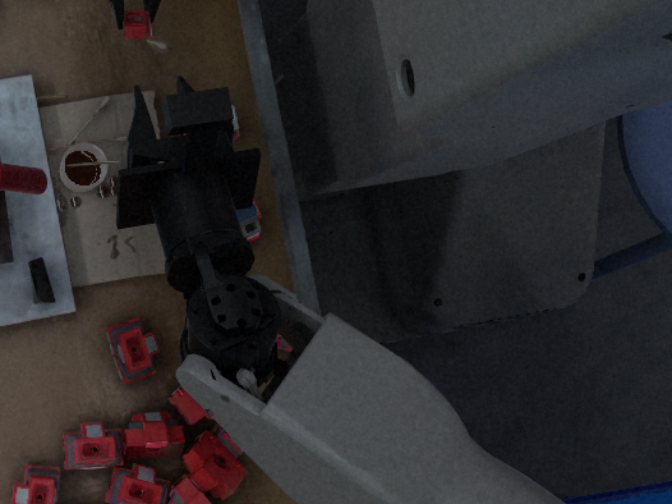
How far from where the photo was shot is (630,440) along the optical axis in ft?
6.853

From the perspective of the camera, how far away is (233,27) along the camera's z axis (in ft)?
3.978

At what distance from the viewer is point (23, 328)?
114.0 centimetres

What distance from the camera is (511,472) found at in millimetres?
933

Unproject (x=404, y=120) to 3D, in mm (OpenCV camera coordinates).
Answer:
(45, -87, 933)

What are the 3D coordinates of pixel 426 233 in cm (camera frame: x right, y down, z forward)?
(10.2, -2.2, 162.2)

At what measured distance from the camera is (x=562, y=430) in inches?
81.17

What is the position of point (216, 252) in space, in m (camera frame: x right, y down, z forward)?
(-0.081, 0.001, 0.944)

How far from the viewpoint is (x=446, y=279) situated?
1625 millimetres

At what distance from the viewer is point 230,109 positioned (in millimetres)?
913

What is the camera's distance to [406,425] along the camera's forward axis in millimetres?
906

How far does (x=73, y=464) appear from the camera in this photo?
44.07 inches
